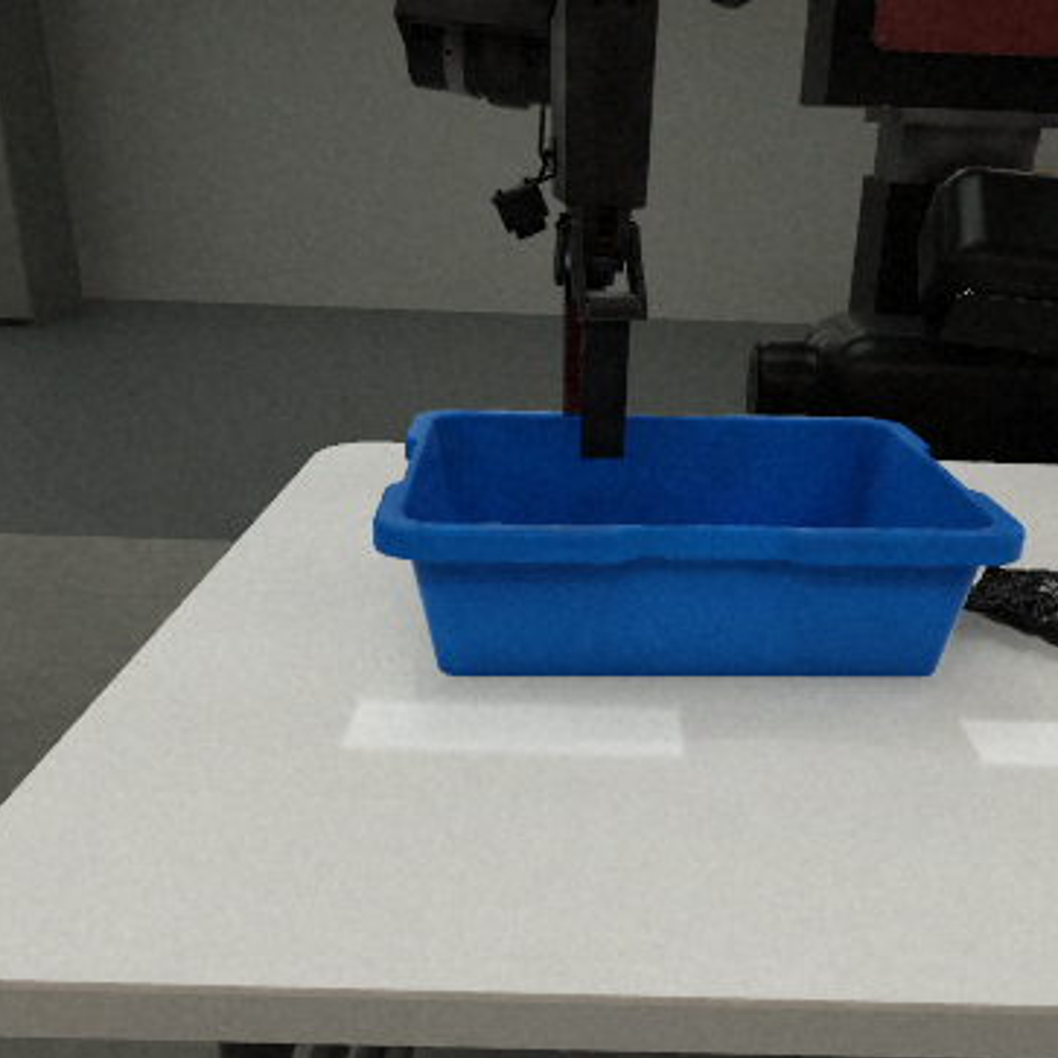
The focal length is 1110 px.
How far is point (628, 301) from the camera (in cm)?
52.7
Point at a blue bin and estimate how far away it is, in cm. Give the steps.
Location: (651, 529)
Edge pixels: (373, 543), (1022, 543)
Apparent size = 1022 - 373 = 649 px
Actual size: about 30.3 cm
Distance = focal length * actual size / apparent size = 1110 * 30.3 / 649 = 51.8 cm
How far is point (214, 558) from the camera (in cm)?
218.3
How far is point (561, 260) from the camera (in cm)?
62.0
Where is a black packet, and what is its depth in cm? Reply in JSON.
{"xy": [1018, 593], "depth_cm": 62.9}
